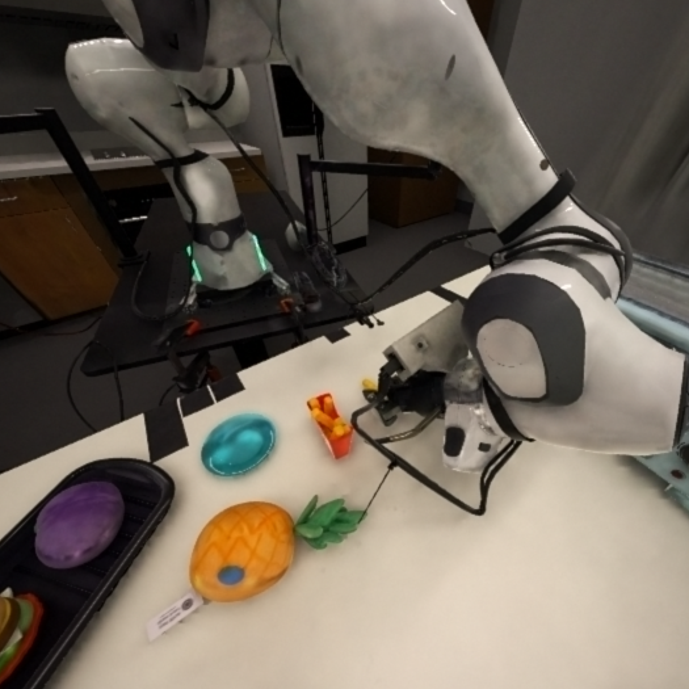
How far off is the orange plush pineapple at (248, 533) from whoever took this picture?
0.265 m.
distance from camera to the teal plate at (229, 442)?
0.433 m.
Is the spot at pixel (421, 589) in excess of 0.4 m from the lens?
No.
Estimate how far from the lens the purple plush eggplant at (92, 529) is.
0.313 m.
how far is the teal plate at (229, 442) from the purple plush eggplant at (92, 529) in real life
0.158 m.
